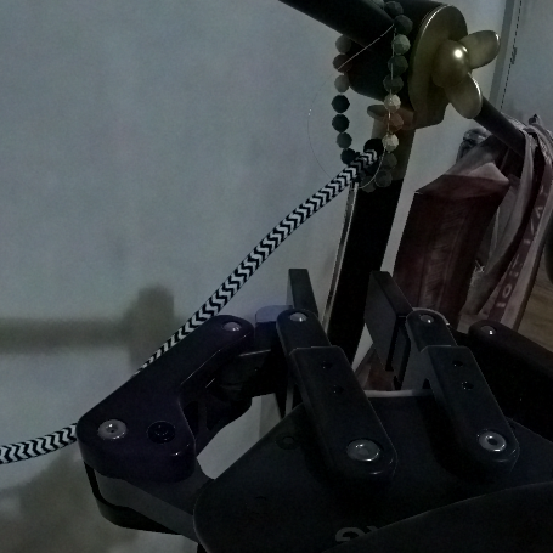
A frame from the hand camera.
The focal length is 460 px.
How much distance separates the camera from the black floor lamp near column 440, row 66? Measure in centimeters. Just the number.
14.7
How much distance separates the camera from the red striped cloth near column 446, row 212? Measure in centimeters. Just the number.
38.5
How much distance separates the camera from the point at column 191, row 381? Measure in centimeters. Just the number.
10.0
How much distance separates the camera from the point at column 311, row 220? Measure in centimeters. Just the number.
67.7
How much distance separates the camera from the point at column 417, row 489? Measure in centimeters. Just the number.
7.5
How much distance separates the camera from the point at column 450, row 91? Measure in centimeters. Just the number.
15.3
